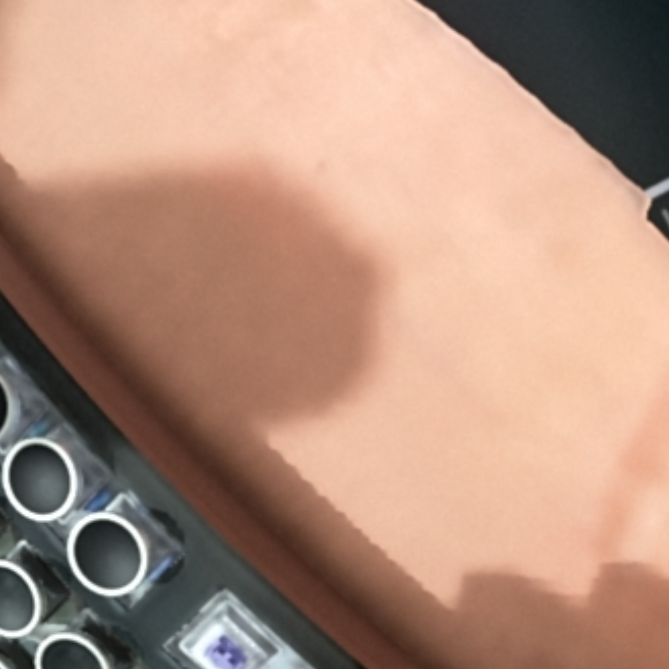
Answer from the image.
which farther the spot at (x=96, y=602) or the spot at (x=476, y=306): The spot at (x=476, y=306)
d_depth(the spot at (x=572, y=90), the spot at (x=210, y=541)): 3 centimetres
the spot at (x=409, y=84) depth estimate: 18 centimetres
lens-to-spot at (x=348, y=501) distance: 17 centimetres
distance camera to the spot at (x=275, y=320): 17 centimetres
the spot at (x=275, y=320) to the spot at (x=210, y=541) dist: 5 centimetres
